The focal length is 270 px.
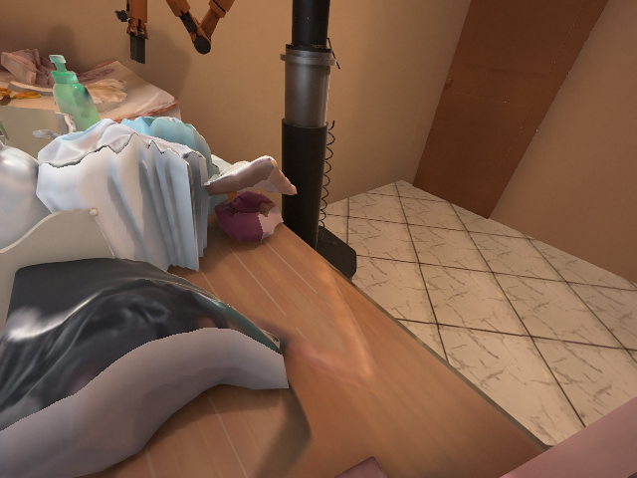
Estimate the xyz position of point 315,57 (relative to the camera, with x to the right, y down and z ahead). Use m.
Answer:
(-0.010, -0.496, 0.728)

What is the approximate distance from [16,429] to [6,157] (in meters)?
0.164

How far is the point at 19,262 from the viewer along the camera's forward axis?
0.610ft

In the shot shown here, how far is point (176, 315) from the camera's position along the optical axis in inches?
6.85

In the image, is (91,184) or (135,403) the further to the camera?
(91,184)

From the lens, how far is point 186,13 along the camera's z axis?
0.896m

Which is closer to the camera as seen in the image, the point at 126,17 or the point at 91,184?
the point at 91,184

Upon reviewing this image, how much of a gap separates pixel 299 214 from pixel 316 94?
1.342 feet

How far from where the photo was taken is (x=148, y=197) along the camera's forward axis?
0.255 meters

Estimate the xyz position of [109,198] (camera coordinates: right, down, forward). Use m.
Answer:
(-0.167, -0.032, 0.214)

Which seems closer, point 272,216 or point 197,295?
point 197,295

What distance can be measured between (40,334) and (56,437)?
6.3 centimetres

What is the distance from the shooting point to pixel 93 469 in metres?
0.152

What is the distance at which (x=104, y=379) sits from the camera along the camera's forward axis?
0.132m

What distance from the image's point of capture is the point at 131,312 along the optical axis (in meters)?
0.161

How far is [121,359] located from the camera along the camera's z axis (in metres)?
0.140

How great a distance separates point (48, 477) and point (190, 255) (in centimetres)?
19.6
